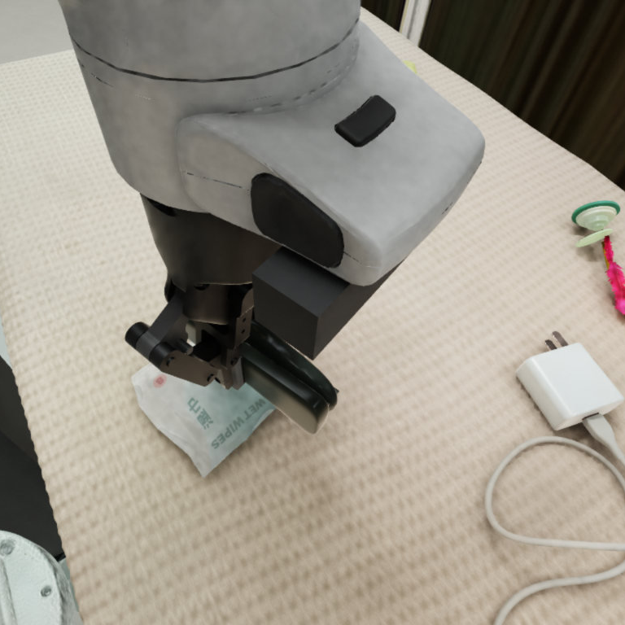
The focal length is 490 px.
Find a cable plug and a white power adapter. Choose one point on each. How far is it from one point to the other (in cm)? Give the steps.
Cable plug: pixel (607, 438), depth ~ 34.8 cm
White power adapter: pixel (565, 391), depth ~ 35.7 cm
Difference in the image plane ~ 4.0 cm
Depth difference = 35.7 - 34.8 = 0.9 cm
Total distance = sqrt(difference in the image plane**2 + depth difference**2) = sqrt(4.0**2 + 0.9**2) = 4.1 cm
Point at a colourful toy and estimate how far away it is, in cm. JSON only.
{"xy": [597, 236], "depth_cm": 46.0}
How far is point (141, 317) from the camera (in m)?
0.42
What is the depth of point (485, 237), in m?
0.49
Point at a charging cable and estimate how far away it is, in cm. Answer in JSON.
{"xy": [488, 493], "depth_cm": 33.4}
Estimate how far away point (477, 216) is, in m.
0.50
